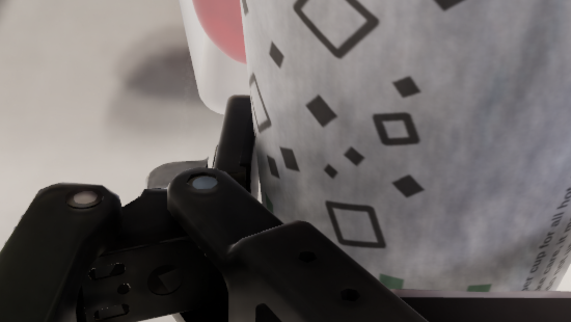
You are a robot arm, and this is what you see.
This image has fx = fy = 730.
Question: Which object lies further away from the lens, the spot at (463, 55) or the spot at (131, 54)?
[A] the spot at (131, 54)
[B] the spot at (463, 55)
Answer: A

Question: Estimate, in the real 3D scene, the distance from the spot at (181, 307) to the spot at (470, 90).
[A] 38.9 cm
[B] 11.2 cm
[C] 20.9 cm
[D] 6.0 cm
Answer: D

Question: Is the spot at (272, 98) set back farther from the camera than the spot at (470, 90)?
[A] No
[B] Yes
Answer: B

Question: Can you tell how far the spot at (308, 34) is from the camera?
[A] 10.4 cm
[B] 14.5 cm
Answer: A

Question: Of the spot at (405, 69) and the spot at (181, 307), which is a longer way from the camera?
[A] the spot at (405, 69)
[B] the spot at (181, 307)
Answer: B

Question: Now find how far the spot at (463, 55) is from the spot at (272, 98).
[A] 3.7 cm
[B] 1.3 cm
[C] 2.2 cm
[D] 0.8 cm
Answer: A

